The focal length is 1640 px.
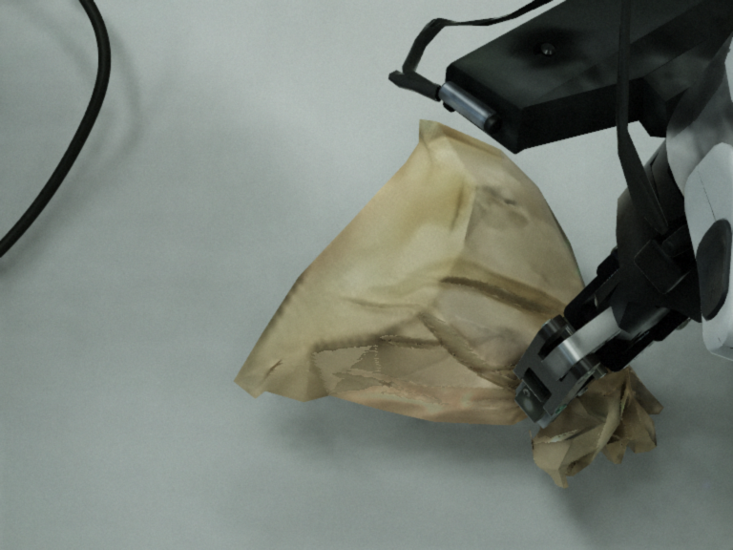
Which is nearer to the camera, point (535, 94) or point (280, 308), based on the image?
point (535, 94)

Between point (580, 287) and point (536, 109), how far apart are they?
7.10 inches

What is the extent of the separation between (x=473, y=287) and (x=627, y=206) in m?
0.11

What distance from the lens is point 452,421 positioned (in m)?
0.75

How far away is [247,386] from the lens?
74.5 cm

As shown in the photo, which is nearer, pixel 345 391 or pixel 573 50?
pixel 573 50

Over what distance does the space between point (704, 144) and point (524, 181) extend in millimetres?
202

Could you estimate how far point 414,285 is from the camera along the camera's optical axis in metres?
0.71

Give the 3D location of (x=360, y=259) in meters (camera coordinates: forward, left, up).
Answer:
(0.729, 0.003, 0.007)

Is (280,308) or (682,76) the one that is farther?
(280,308)

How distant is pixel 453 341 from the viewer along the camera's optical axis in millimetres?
712

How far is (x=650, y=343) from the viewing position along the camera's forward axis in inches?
25.80

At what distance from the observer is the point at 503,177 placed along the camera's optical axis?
0.75 meters

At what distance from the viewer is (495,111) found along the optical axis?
57.9cm

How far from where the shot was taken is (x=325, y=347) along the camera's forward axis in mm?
723

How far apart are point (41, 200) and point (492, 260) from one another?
242 millimetres

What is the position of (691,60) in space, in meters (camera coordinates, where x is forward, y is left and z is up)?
(0.605, -0.120, 0.079)
